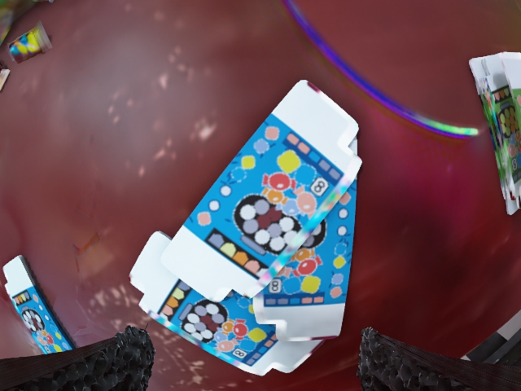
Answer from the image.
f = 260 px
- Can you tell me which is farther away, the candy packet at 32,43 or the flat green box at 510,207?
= flat green box
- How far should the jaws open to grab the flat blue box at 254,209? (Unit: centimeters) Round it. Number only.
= 6
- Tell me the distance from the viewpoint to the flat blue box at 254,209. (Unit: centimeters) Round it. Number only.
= 14
